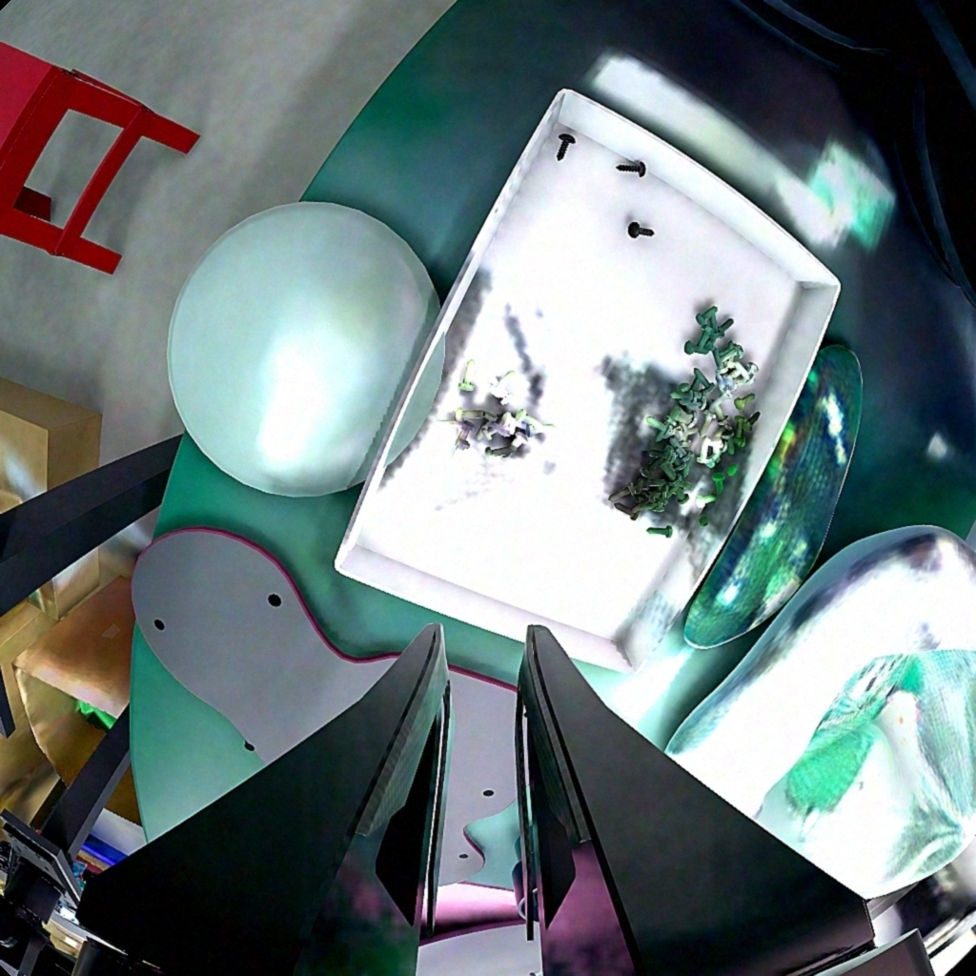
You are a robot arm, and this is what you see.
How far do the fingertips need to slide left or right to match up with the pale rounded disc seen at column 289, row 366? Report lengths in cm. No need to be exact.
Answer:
left: 5 cm
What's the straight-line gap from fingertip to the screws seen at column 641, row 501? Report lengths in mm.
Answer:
83 mm
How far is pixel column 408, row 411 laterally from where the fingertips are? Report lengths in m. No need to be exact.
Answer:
left: 0.02 m
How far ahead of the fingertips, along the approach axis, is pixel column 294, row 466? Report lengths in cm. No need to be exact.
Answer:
5 cm
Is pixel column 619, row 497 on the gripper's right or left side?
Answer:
right
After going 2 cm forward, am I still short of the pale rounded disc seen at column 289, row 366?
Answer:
yes
